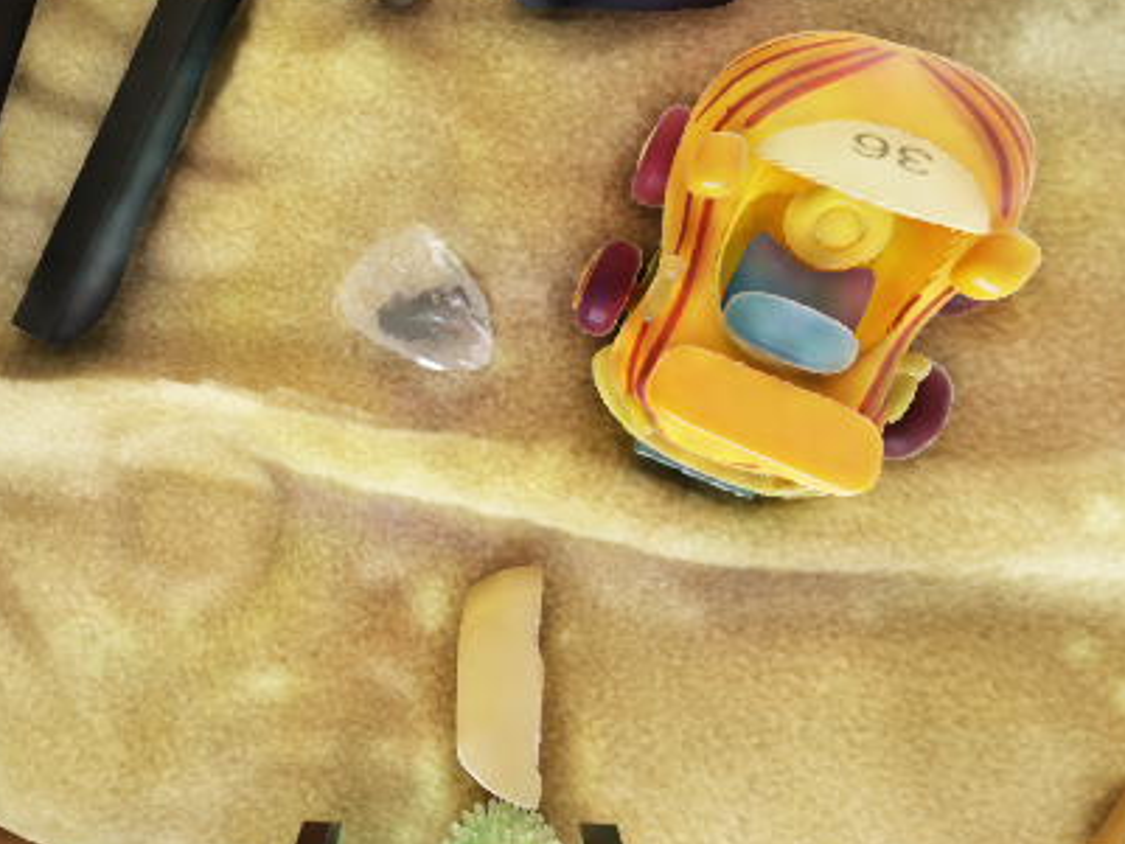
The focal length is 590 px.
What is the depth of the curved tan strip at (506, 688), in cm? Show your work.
Real size ≈ 2.3 cm
Edge pixels: (457, 688), (540, 688)
Size in pixels = 540 - 457 = 83 px
Distance from the camera = focal length · real size / size in pixels = 590 · 2.3 / 83 = 16.3 cm
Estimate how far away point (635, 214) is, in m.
0.189
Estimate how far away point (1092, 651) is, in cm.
15.8
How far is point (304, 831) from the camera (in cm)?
10.4
